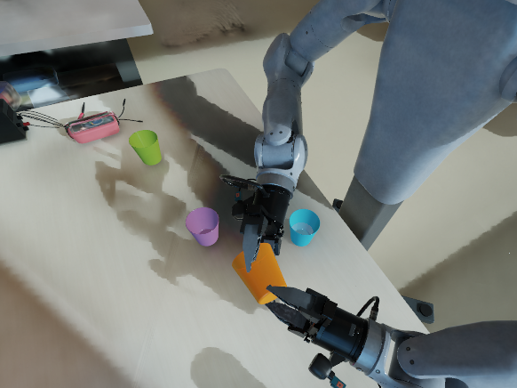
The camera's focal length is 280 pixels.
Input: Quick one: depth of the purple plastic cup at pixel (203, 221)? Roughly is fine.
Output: 28 in
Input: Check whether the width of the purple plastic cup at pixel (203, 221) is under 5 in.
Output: yes
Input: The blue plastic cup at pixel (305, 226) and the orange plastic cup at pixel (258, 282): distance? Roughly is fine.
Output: 12 in
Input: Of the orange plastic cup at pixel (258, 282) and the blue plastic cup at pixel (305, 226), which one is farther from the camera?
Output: the blue plastic cup
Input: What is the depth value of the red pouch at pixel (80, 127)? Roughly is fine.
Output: 33 in
